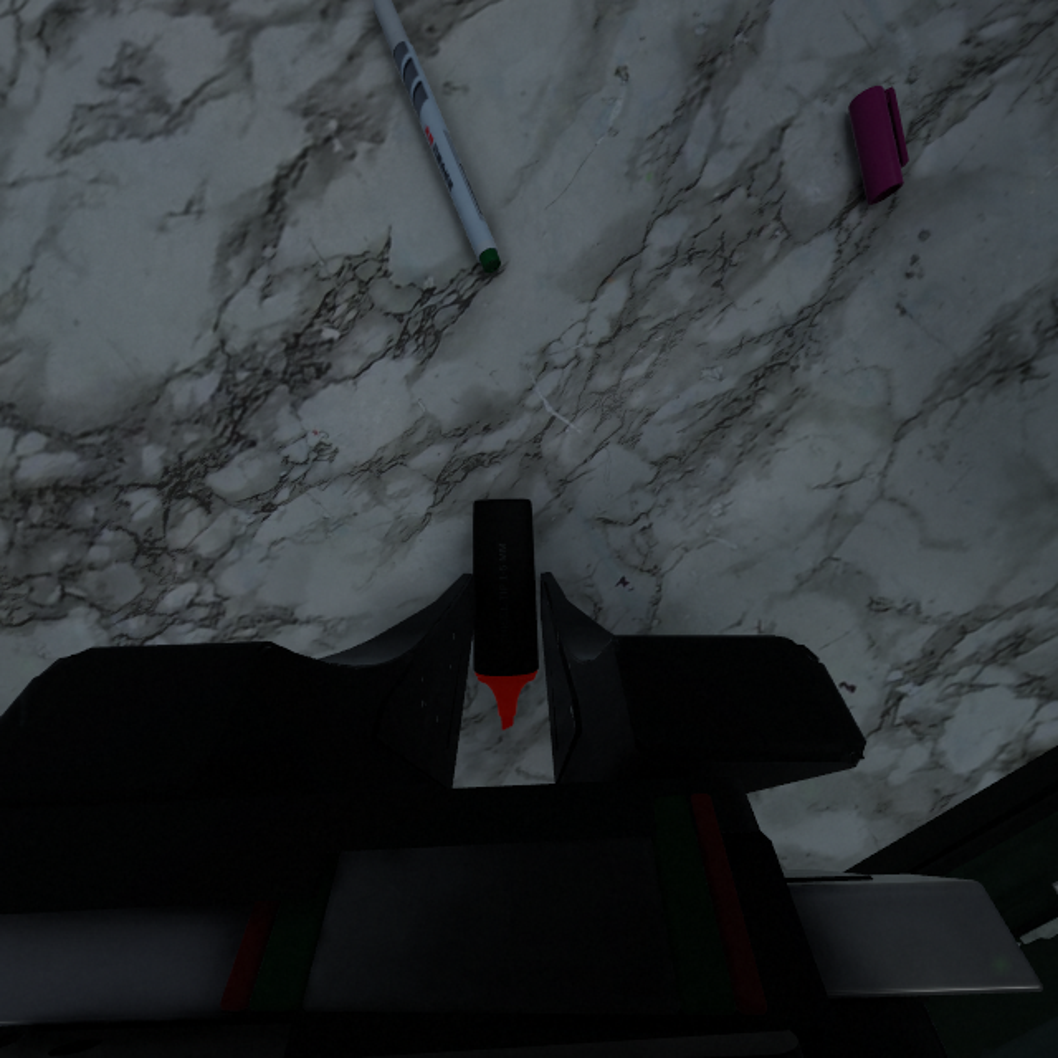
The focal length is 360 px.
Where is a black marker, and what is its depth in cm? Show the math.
Location: (509, 660)
Endpoints: (505, 499), (505, 729)
Apparent size = 729 - 499 = 230 px
Real size ≈ 9.5 cm
Distance from the camera = focal length · real size / apparent size = 360 · 9.5 / 230 = 14.9 cm
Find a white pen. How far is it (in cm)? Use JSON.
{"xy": [443, 149], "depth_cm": 16.1}
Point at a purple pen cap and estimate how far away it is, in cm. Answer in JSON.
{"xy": [875, 129], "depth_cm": 16.1}
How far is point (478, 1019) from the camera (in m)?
0.02
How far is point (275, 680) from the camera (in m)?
0.03
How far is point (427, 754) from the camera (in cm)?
8.0
